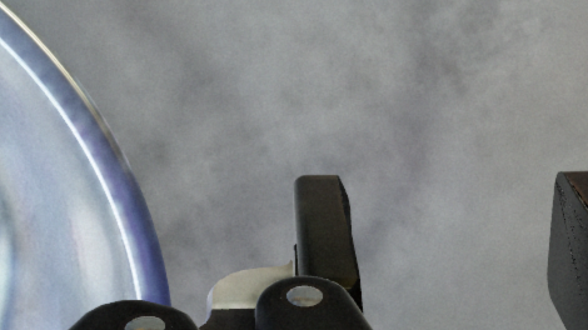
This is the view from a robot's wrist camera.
> So how far away from us is point <323, 209> in this picture?
roughly 0.153 m
> Estimate depth: point <441, 155>.
roughly 0.293 m
> From this vantage point, how far off is point <388, 260>?
roughly 0.300 m
> How far is point <213, 124> from where the picture was taken?
roughly 0.287 m
> Guess how far point <20, 209> is from the lens.
roughly 0.282 m
> Check: point <329, 121> nearer than 0.2 m to camera? True or false?
false
> Calculate the distance from point <329, 121> to point <20, 209>.
roughly 0.086 m
> How far is point <357, 60> from me, looking through this camera?
roughly 0.285 m
